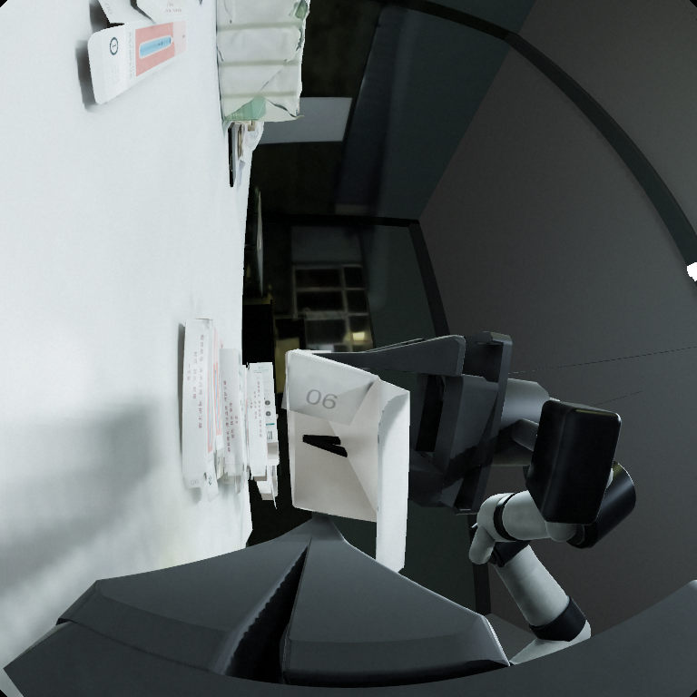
How far does the surface at [297, 373] lie from the point of view of this shot? I need it in inches. Digits only. Answer: 3.8
How far does the folded box @ [322, 383] lie from the point of view of this shot? I need it in inches. Digits only. Answer: 3.9
How far does the surface at [242, 59] lie from the point of view of this shot? I need it in inches. Digits only. Answer: 16.0
How far does the surface at [204, 599] lie from the point of view of this shot? I need it in inches. Digits only. Answer: 1.0
How far does the surface at [576, 407] lie from the point of view of this shot? I need it in inches. Digits only. Answer: 3.7
